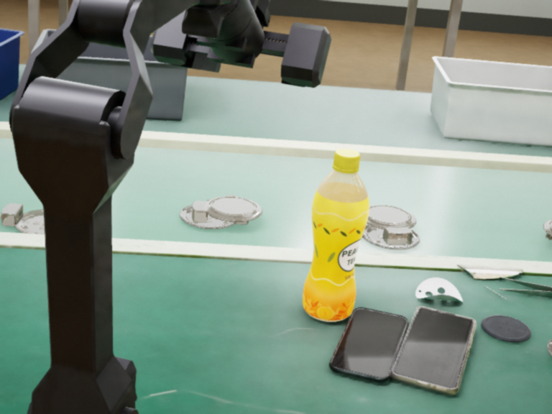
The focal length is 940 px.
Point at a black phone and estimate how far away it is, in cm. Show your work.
Position in the image: (423, 343)
Opposite edges: (402, 340), (467, 358)
Span in the image = sqrt((467 - 402)**2 + (358 - 340)**2) = 67 px
Actual span ~ 8.0 cm
Depth = focal length * actual span / span in the image = 940 * 8.0 / 67 = 112.2 cm
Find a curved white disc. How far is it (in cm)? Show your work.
Position in the image: (439, 282)
Opposite edges: (417, 287), (457, 290)
Span in the image = sqrt((457 - 417)**2 + (290 - 287)**2) = 40 px
Actual span ~ 5.5 cm
Depth = focal length * actual span / span in the image = 940 * 5.5 / 40 = 129.2 cm
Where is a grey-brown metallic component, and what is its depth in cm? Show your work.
Position in the image: (241, 209)
Opposite edges: (192, 208), (260, 207)
Span in the image = sqrt((260 - 192)**2 + (208 - 207)**2) = 68 px
Actual span ~ 10.8 cm
Depth = focal length * actual span / span in the image = 940 * 10.8 / 68 = 149.3 cm
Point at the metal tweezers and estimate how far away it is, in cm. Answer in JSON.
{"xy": [547, 292], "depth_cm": 130.3}
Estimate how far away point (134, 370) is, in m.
0.780
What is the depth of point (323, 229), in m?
1.138
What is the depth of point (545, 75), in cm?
201.0
